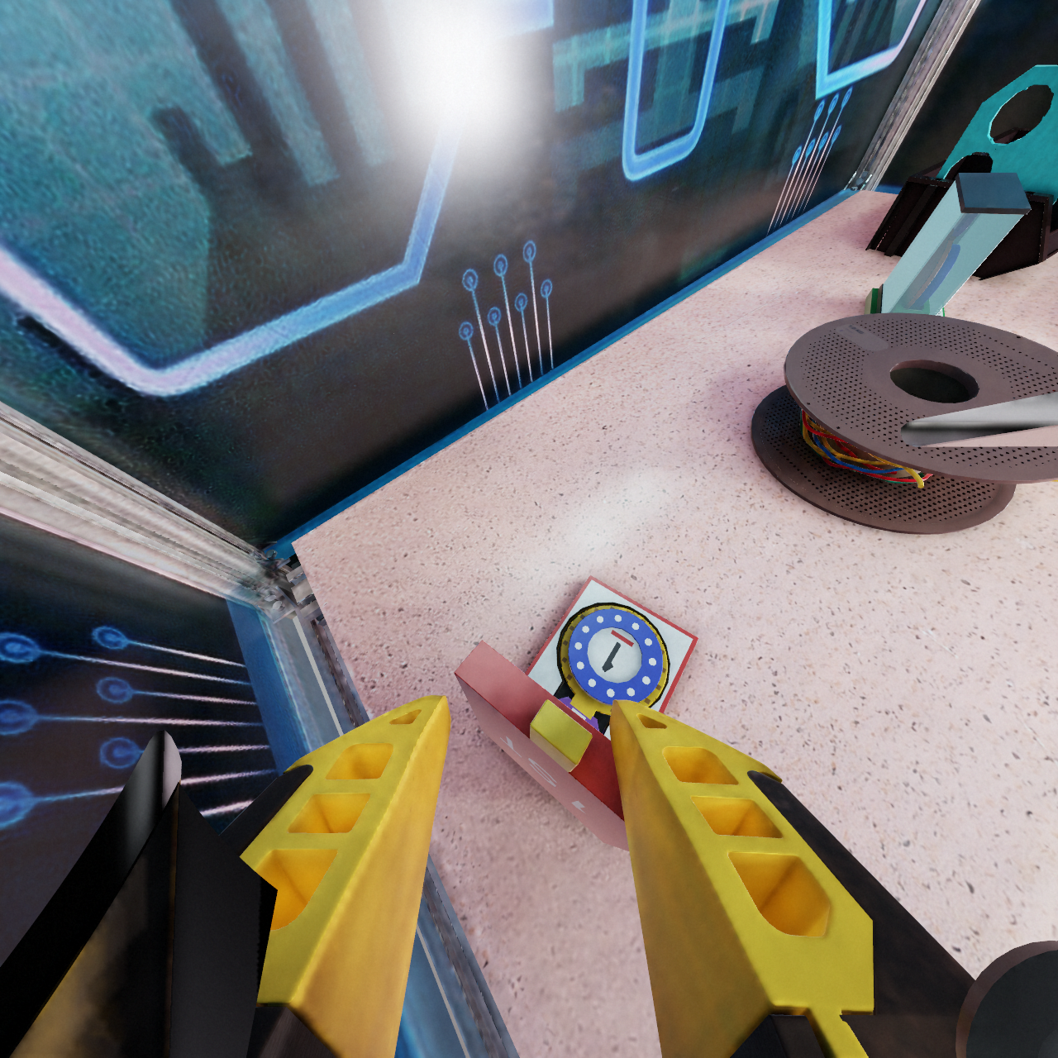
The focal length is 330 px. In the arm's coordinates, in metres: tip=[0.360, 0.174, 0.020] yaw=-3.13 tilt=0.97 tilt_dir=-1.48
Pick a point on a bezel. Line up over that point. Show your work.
Bezel: at (576, 658)
Going straight down, the gripper lands at: (531, 714)
Gap right in the picture ≈ 0.019 m
Gap up in the picture ≈ 0.037 m
Picture right, in the arm's axes = (cos(yaw), sin(yaw)) = (cos(-3.13), sin(-3.13)) = (-1.000, -0.012)
Picture up, in the arm's axes = (-sin(yaw), cos(yaw)) = (0.012, -1.000)
Move = gap right × picture right + gap up × picture up = 0.019 × (-1.000, -0.012) + 0.037 × (0.012, -1.000) = (-0.019, -0.037) m
Goal = tip + move = (0.360, 0.174) + (-0.019, -0.037) = (0.341, 0.137) m
Length of the move = √((-0.019)² + (-0.037)²) = 0.042 m
Lined up before moving (within 0.02 m)? 0.042 ≥ 0.02, so no
